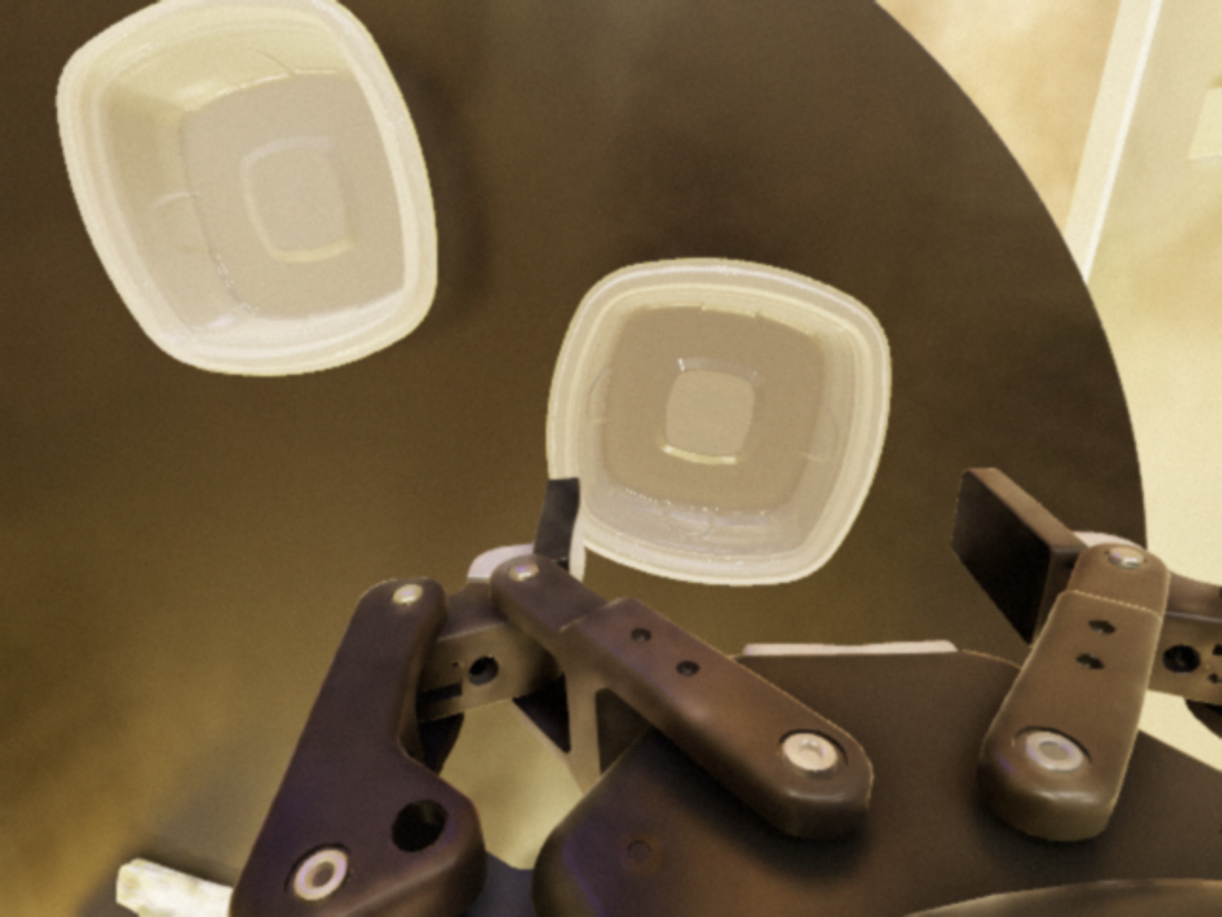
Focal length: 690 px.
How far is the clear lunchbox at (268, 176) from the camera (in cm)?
35.4
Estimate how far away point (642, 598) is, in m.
0.458
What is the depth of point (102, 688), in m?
0.522
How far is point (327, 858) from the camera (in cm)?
6.8
